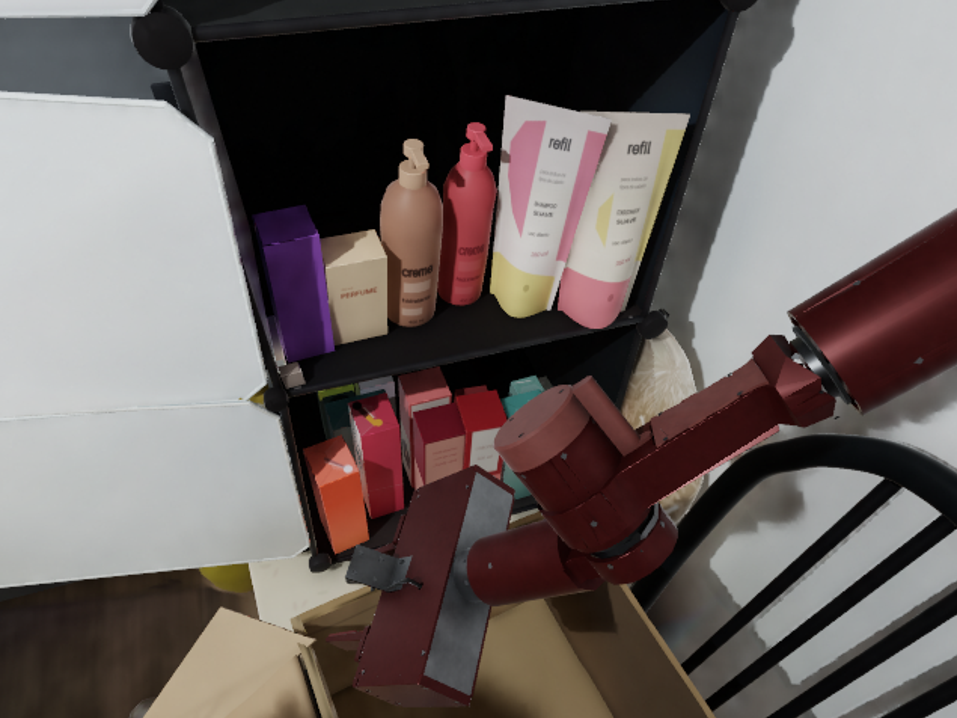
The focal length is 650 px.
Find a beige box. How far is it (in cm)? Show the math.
Pixel: (354, 308)
Edge pixels: (327, 291), (387, 282)
Size in pixels = sqrt((387 - 327)^2 + (291 - 282)^2) = 61 px
Actual size ≈ 5.9 cm
Distance from the camera = focal length * actual size / size in pixels = 650 * 5.9 / 61 = 62.9 cm
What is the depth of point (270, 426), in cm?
66.6
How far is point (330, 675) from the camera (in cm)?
73.5
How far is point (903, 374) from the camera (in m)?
0.281
